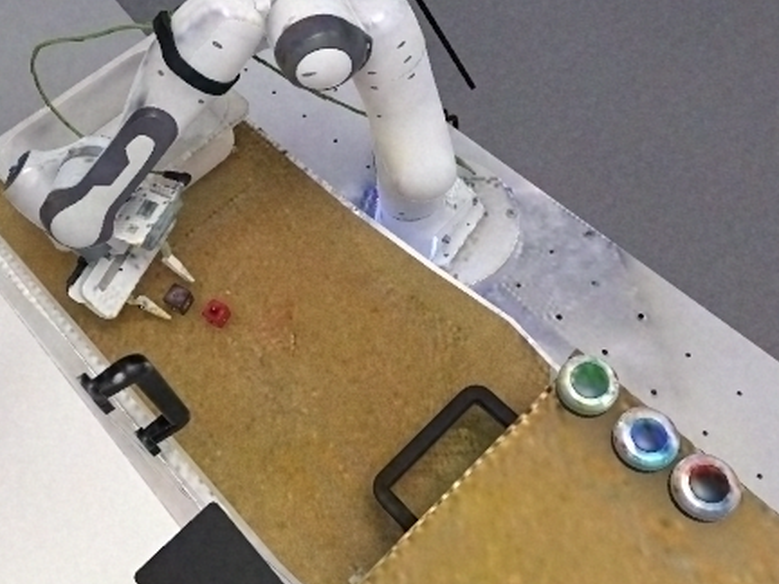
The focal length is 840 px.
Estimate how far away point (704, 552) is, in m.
0.931
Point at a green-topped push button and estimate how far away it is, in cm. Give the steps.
Position in the image: (572, 402)
Edges: (555, 386), (618, 386)
Span in pixels = 618 - 555 = 63 px
Actual span ≈ 7.2 cm
Depth = focal length * actual span / span in pixels = 840 * 7.2 / 63 = 96.0 cm
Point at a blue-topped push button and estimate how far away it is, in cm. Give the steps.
Position in the image: (630, 451)
Edges: (622, 463), (668, 416)
Span in pixels = sqrt((668 - 622)^2 + (463 - 416)^2) = 66 px
Actual span ≈ 7.7 cm
Depth = focal length * actual span / span in pixels = 840 * 7.7 / 66 = 98.0 cm
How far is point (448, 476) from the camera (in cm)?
121.1
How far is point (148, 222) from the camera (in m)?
1.204
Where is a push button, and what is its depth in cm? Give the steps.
Position in the image: (724, 507)
Edges: (681, 511), (728, 465)
Span in pixels = sqrt((728 - 681)^2 + (511 - 465)^2) = 66 px
Actual span ≈ 7.4 cm
Depth = focal length * actual span / span in pixels = 840 * 7.4 / 66 = 94.2 cm
